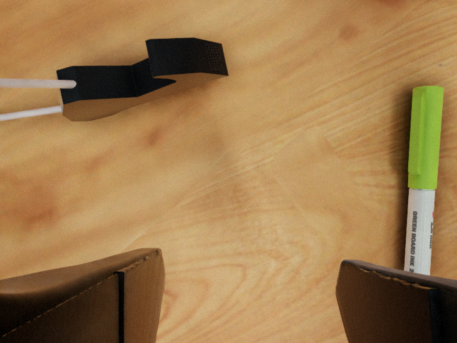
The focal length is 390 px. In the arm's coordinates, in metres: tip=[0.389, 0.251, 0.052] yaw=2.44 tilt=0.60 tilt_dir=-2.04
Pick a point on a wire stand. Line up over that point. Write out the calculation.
Wire stand: at (155, 81)
Going straight down, the gripper lands at: (270, 213)
Gap right in the picture ≈ -0.046 m
Gap up in the picture ≈ 0.056 m
Picture right, in the arm's axes = (cos(yaw), sin(yaw)) = (cos(2.44), sin(2.44)) = (-0.764, 0.645)
Picture up, in the arm's axes = (-sin(yaw), cos(yaw)) = (-0.645, -0.764)
Move = gap right × picture right + gap up × picture up = -0.046 × (-0.764, 0.645) + 0.056 × (-0.645, -0.764) = (-0.001, -0.072) m
New position = tip + move = (0.389, 0.251) + (-0.001, -0.072) = (0.388, 0.179) m
Distance to move = √((-0.001)² + (-0.072)²) = 0.072 m
Lined up already (within 0.02 m)? 0.072 ≥ 0.02, so no
